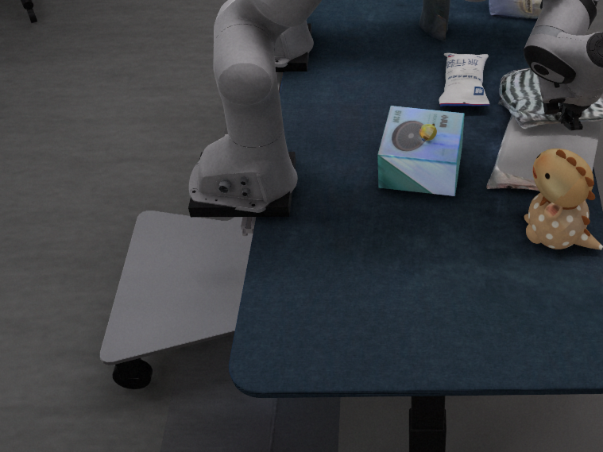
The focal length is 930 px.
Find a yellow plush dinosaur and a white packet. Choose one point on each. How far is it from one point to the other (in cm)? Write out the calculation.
Yellow plush dinosaur: at (557, 168), depth ≈ 175.3 cm
White packet: at (469, 67), depth ≈ 220.6 cm
Offset in the image plane ≈ 28.9 cm
Depth offset = 220.6 − 175.3 = 45.3 cm
Straight-line distance = √(offset in the image plane² + depth offset²) = √(28.9² + 45.3²) = 53.7 cm
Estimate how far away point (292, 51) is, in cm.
225.2
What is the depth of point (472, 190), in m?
1.966
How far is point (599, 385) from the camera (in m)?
1.616
